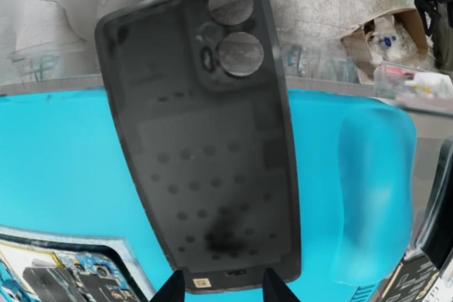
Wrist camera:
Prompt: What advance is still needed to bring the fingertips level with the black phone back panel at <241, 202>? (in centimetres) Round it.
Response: Approximately 2 cm.

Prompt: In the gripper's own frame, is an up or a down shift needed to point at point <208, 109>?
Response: In the gripper frame, pointing straight at point <208, 109> requires the gripper to move up.

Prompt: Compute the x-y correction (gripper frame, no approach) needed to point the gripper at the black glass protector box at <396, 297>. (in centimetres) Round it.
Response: Move the gripper 16 cm to the right and 9 cm down.

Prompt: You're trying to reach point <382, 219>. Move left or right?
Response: Right for point <382, 219>.

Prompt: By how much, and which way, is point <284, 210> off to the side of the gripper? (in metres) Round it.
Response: Maybe 0.03 m to the right.

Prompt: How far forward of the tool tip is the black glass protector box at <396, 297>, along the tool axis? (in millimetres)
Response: 14 mm along the approach axis.

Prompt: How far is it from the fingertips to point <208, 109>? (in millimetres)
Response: Close to 78 mm.

